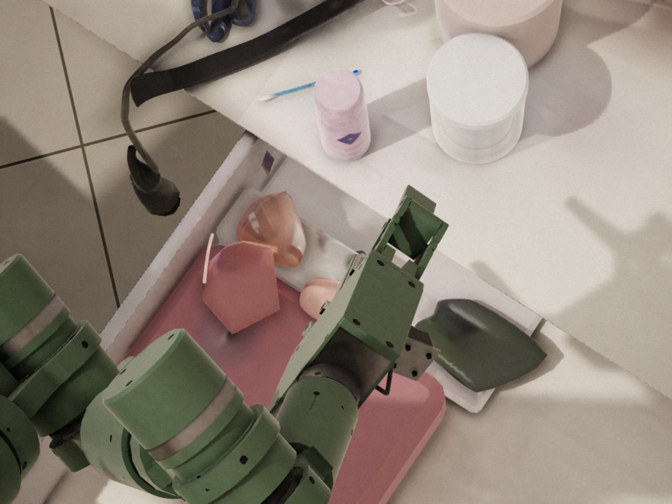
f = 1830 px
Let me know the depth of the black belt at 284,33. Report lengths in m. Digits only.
1.44

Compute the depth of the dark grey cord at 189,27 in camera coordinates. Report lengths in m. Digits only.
1.43

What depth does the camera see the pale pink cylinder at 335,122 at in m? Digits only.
1.34

